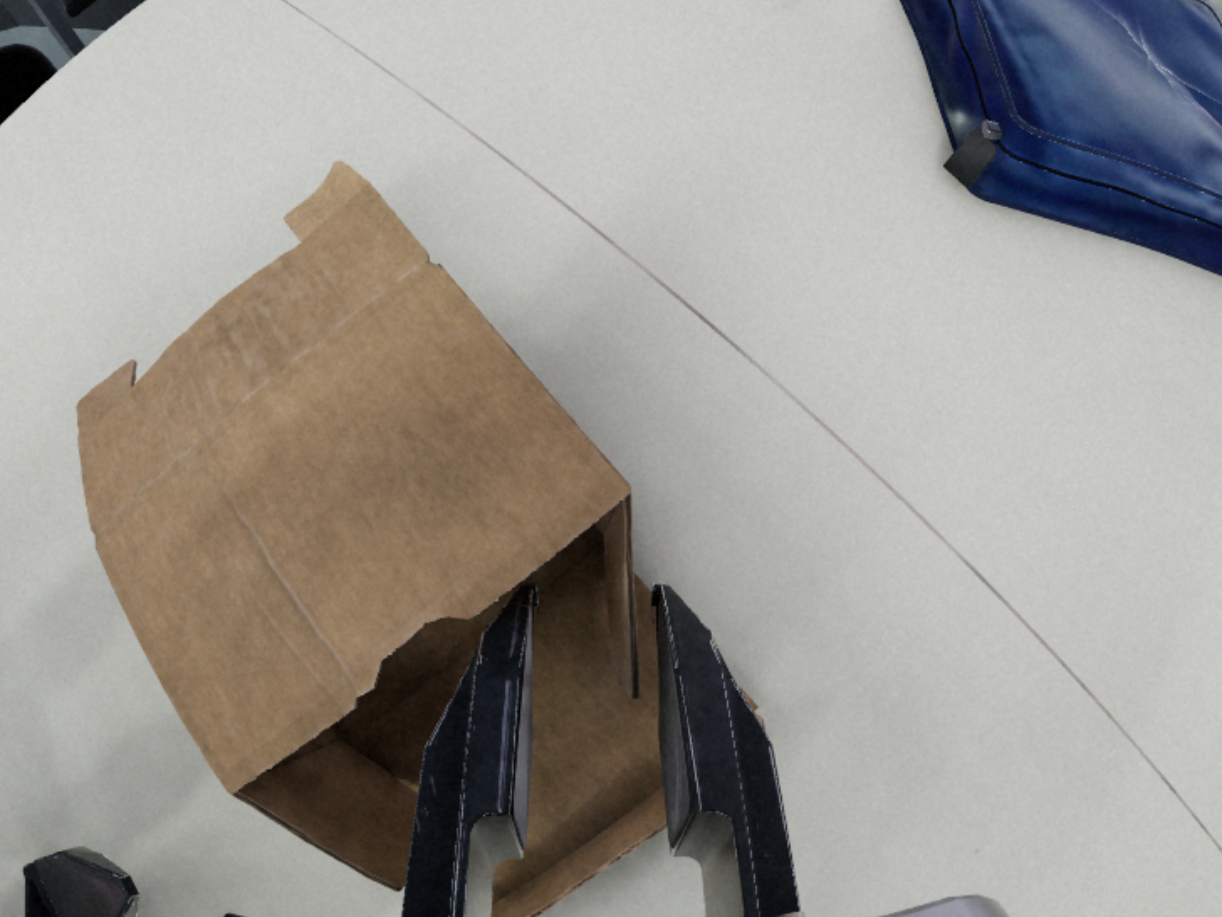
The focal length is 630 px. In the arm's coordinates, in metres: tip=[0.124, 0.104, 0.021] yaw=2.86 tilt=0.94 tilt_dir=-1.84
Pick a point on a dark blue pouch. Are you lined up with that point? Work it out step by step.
Dark blue pouch: pixel (1018, 39)
Going straight down, the gripper lands at: (594, 596)
Offset right in the image ≈ 0.183 m
Offset up in the image ≈ 0.200 m
Image right, in the arm's axes = (cos(yaw), sin(yaw)) = (cos(2.86), sin(2.86)) = (-0.961, 0.278)
Image up, in the arm's axes = (-sin(yaw), cos(yaw)) = (-0.278, -0.961)
Move = offset right × image right + offset up × image up = 0.183 × (-0.961, 0.278) + 0.200 × (-0.278, -0.961) = (-0.231, -0.141) m
Goal = tip + move = (0.124, 0.104) + (-0.231, -0.141) = (-0.107, -0.037) m
Distance to move = √((-0.231)² + (-0.141)²) = 0.271 m
Lined up (within 0.02 m)? 0.271 ≥ 0.02, so no
